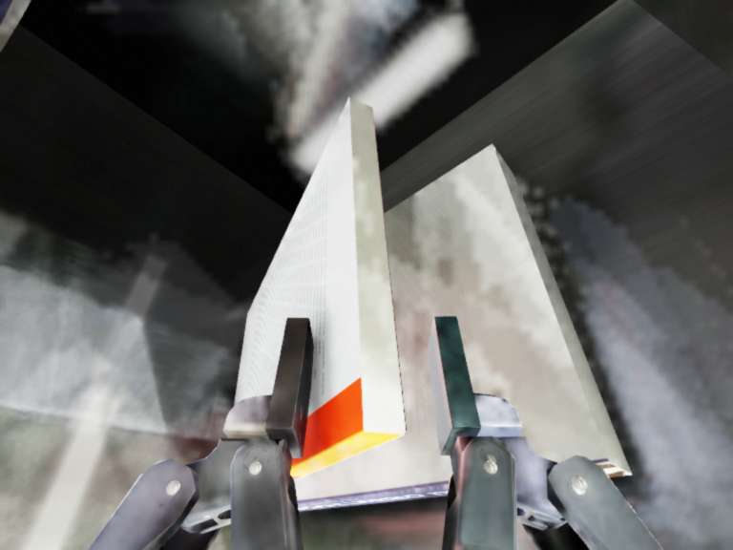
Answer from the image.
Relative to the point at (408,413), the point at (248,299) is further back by 14.2 cm.
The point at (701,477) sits 13.1 cm from the camera.
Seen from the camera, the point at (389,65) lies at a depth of 29.7 cm.
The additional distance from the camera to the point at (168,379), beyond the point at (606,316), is 7.3 cm.
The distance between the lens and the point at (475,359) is 17.4 cm.
